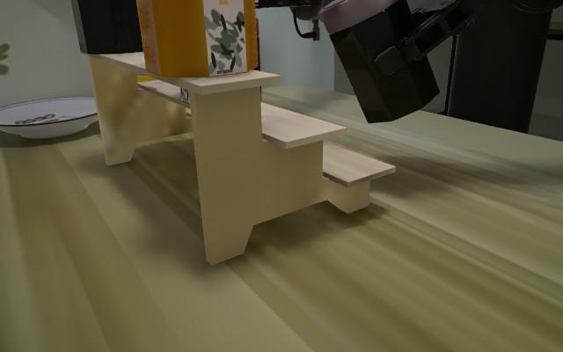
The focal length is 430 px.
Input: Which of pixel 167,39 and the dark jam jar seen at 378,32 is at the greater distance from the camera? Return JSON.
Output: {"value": "dark jam jar seen at 378,32"}
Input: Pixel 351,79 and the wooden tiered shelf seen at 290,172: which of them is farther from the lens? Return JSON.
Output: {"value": "pixel 351,79"}
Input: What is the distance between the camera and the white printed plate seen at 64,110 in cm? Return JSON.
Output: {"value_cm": 69.9}
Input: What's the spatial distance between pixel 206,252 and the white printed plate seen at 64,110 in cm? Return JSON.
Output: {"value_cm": 52.4}
